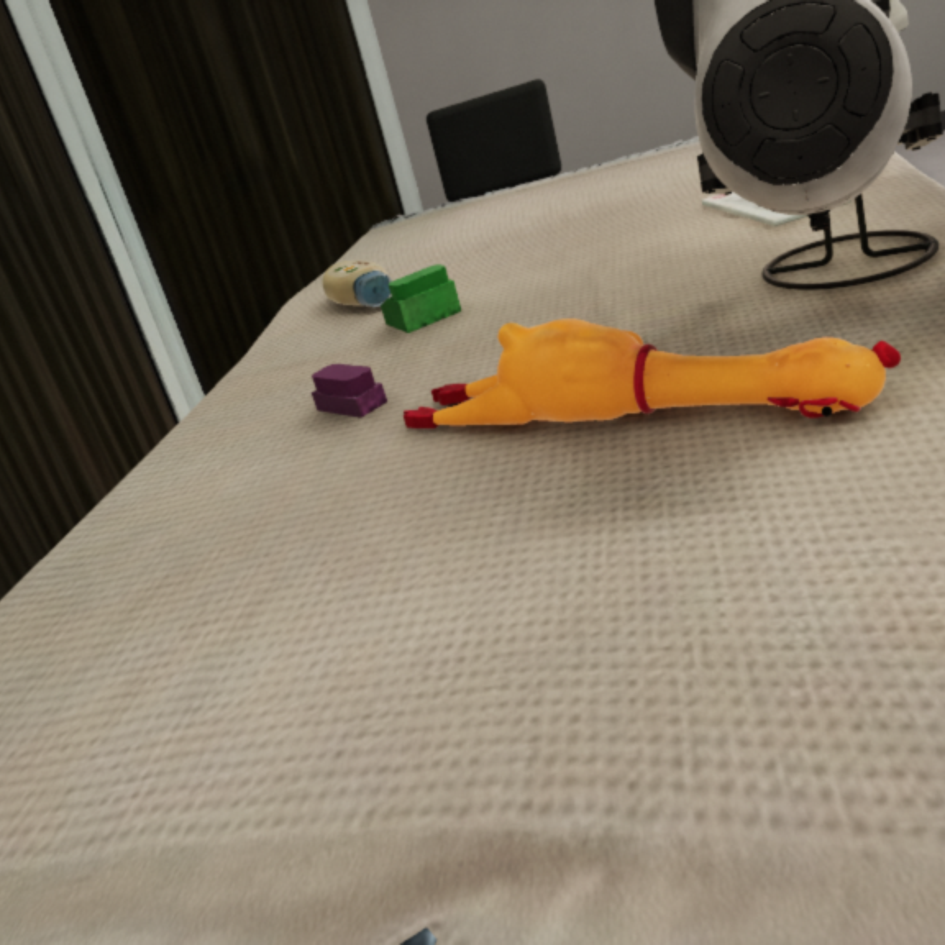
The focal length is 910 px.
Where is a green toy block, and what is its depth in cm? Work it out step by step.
Pixel: (432, 283)
Opposite edges: (382, 314), (455, 285)
Size in the image = sqrt((455 - 382)**2 + (314 - 285)**2) = 79 px
Actual size ~ 8.7 cm
Depth = focal length * actual size / size in the image = 910 * 8.7 / 79 = 100.2 cm
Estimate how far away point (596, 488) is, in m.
0.551
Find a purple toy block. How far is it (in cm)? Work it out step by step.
Pixel: (356, 381)
Opposite edges: (349, 364), (349, 416)
Size in the image = 416 - 364 = 52 px
Actual size ~ 4.7 cm
Depth = focal length * actual size / size in the image = 910 * 4.7 / 52 = 82.2 cm
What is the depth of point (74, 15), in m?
1.735
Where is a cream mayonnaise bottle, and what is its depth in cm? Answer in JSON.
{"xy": [342, 287], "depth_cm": 110.7}
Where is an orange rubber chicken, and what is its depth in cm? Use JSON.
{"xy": [553, 378], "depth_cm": 61.0}
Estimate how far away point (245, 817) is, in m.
0.389
